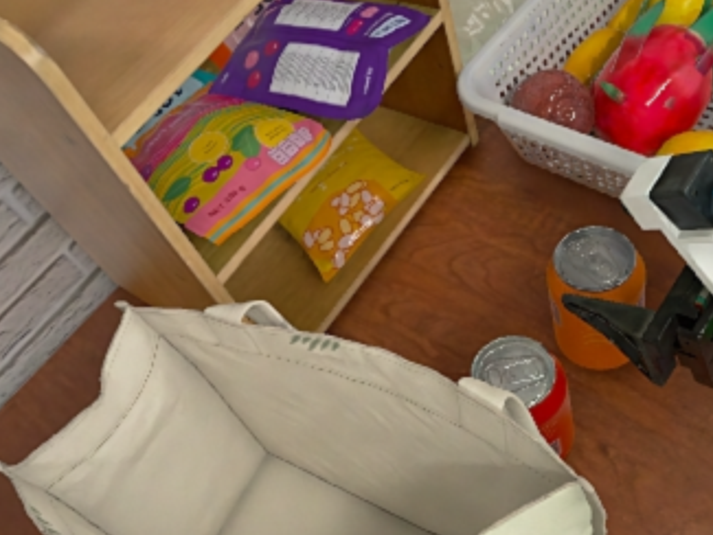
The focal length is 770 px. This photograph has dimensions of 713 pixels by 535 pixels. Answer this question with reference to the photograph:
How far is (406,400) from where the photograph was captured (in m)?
0.423

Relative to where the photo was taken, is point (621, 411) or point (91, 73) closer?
point (91, 73)

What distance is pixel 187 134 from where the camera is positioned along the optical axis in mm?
596

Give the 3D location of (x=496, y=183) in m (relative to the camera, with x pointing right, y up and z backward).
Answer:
(0.134, 0.082, -0.754)

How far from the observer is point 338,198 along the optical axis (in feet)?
2.386

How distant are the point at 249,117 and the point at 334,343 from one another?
250 millimetres

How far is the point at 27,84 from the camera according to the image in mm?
412

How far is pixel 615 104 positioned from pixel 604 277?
0.201 metres

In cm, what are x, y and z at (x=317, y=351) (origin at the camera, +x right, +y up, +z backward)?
(-2.3, -4.7, -43.1)

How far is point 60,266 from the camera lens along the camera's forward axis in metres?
0.783

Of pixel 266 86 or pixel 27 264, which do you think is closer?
pixel 266 86

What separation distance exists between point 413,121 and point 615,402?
0.351 meters

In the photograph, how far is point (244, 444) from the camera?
2.022ft

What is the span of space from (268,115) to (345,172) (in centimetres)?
15.2

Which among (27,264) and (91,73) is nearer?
(91,73)

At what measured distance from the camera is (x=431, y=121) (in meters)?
0.793

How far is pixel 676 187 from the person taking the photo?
1.304ft

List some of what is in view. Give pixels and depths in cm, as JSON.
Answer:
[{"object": "purple snack bag", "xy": [295, 38], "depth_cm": 62.9}, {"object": "pink red fruit", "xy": [663, 86], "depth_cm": 64.9}]
